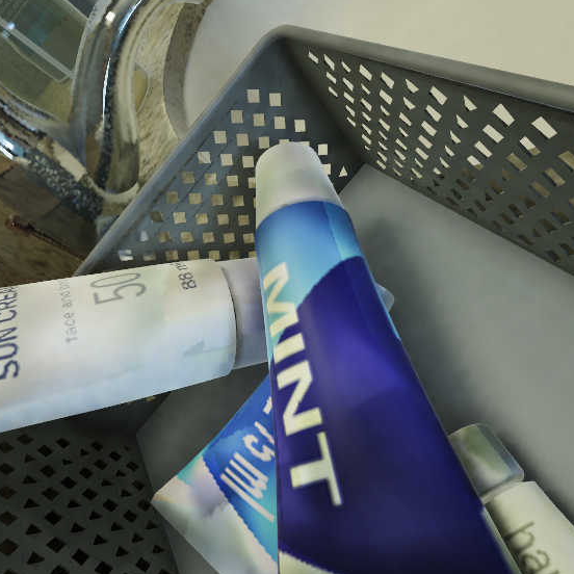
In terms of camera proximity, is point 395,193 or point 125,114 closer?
point 395,193

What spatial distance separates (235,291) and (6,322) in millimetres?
57

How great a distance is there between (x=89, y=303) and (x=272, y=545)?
0.253ft

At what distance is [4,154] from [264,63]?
0.135 m

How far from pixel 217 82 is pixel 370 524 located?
1.254ft

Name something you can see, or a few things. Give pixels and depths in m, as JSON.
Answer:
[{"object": "faucet", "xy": [34, 152], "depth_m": 0.202}, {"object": "grey container", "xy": [492, 303], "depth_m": 0.119}, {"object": "toothpaste tube", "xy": [372, 502], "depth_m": 0.082}, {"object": "white tube", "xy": [57, 332], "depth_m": 0.108}]

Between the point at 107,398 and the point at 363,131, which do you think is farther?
the point at 363,131

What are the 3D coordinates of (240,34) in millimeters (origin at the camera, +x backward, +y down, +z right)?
(-415, -237, -44)

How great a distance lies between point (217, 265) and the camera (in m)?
0.133

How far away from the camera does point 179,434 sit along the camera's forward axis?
168 millimetres

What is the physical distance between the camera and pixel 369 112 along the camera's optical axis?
12.5cm

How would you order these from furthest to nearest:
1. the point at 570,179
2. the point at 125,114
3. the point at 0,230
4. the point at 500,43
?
1. the point at 500,43
2. the point at 0,230
3. the point at 125,114
4. the point at 570,179

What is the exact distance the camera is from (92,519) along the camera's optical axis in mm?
145

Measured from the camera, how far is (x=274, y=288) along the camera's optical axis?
0.340ft

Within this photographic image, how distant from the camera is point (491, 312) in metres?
0.118

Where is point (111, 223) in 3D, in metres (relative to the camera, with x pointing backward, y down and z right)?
(-0.232, -0.033, -0.091)

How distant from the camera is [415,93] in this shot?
0.098 m

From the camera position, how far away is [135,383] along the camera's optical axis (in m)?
0.114
